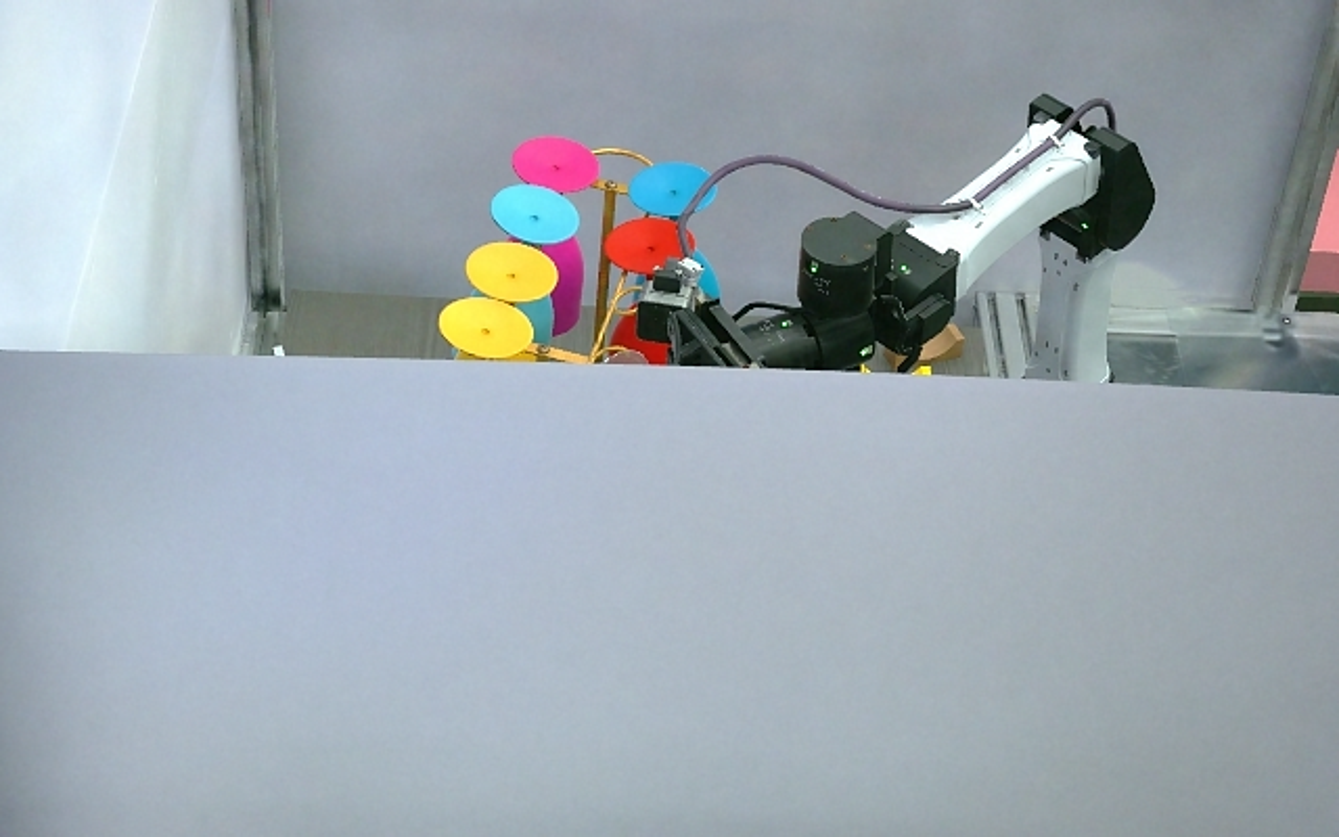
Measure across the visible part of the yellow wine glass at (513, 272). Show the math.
True size ≈ 7.6 cm
Endpoints: (469, 256), (554, 288)
Size in pixels = √((554 - 469)² + (288 - 256)²) = 91 px
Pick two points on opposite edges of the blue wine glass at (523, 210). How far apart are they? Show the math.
True size ≈ 7.6 cm
Endpoints: (493, 195), (572, 234)
Size in pixels = √((572 - 493)² + (234 - 195)²) = 88 px
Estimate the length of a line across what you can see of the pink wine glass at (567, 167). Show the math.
True size ≈ 7.5 cm
Endpoints: (515, 152), (598, 176)
Size in pixels = √((598 - 515)² + (176 - 152)²) = 86 px
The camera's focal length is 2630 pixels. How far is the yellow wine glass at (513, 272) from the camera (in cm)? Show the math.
Depth = focal length · true size / size in pixels = 2630 · 7.6 / 91 = 219.6 cm
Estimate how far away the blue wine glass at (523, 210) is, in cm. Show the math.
Depth = focal length · true size / size in pixels = 2630 · 7.6 / 88 = 227.1 cm
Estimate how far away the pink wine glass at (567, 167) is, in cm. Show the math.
Depth = focal length · true size / size in pixels = 2630 · 7.5 / 86 = 229.4 cm
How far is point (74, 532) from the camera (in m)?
1.231
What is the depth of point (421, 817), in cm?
136.9
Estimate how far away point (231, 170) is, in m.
2.494
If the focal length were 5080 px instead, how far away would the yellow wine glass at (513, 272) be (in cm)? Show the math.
Depth = focal length · true size / size in pixels = 5080 · 7.6 / 91 = 424.3 cm
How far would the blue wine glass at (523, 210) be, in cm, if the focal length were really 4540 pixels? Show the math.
Depth = focal length · true size / size in pixels = 4540 · 7.6 / 88 = 392.1 cm
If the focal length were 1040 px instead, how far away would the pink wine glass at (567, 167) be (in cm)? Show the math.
Depth = focal length · true size / size in pixels = 1040 · 7.5 / 86 = 90.7 cm
